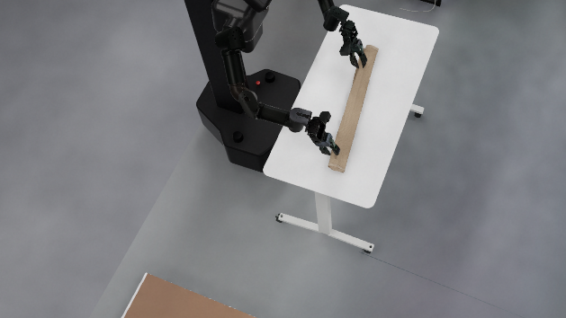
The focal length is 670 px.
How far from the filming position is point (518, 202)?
4045 mm

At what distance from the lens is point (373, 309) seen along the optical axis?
149.28 inches

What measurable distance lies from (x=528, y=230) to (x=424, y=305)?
31.26 inches

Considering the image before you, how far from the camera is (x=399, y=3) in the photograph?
4874 mm

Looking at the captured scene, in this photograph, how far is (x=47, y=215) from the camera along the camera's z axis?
423.7cm

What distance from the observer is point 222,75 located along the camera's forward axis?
3.813m

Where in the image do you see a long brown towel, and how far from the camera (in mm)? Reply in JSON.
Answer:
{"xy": [348, 120], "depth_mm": 3459}

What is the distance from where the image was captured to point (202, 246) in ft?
13.304

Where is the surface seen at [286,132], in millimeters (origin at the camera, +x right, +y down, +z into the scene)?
(19, -139, 3491)

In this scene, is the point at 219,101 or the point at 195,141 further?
the point at 195,141

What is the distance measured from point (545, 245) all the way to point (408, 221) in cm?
79.8

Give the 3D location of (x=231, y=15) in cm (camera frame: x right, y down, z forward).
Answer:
(-24.5, -68.6, 318.0)

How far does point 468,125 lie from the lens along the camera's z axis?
4332mm

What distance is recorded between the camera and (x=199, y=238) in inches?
160.73

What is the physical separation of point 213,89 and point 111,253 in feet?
3.900

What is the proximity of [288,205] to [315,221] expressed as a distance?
20.2 cm

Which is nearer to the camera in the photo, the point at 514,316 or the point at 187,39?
the point at 514,316

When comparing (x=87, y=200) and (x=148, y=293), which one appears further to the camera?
(x=87, y=200)
